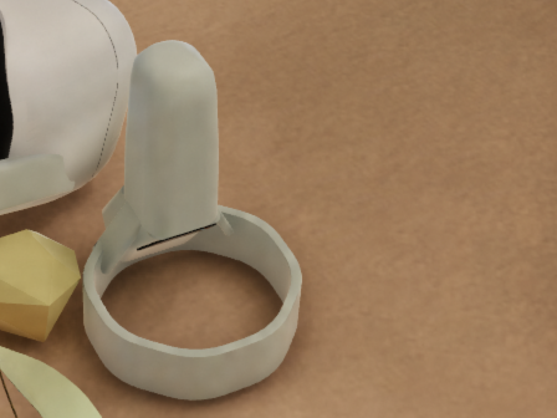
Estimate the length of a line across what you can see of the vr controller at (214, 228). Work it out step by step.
Real size ≈ 7.8 cm
Edge pixels: (108, 202), (287, 246)
Size in pixels = √((287 − 108)² + (246 − 202)²) = 184 px
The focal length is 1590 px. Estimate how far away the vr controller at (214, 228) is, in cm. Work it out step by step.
Depth = focal length × real size ÷ size in pixels = 1590 × 7.8 ÷ 184 = 67.4 cm
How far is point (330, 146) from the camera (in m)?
0.772
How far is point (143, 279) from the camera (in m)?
0.698
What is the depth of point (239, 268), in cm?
70.7
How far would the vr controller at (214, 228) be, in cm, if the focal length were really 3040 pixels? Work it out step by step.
Depth = focal length × real size ÷ size in pixels = 3040 × 7.8 ÷ 184 = 128.9 cm
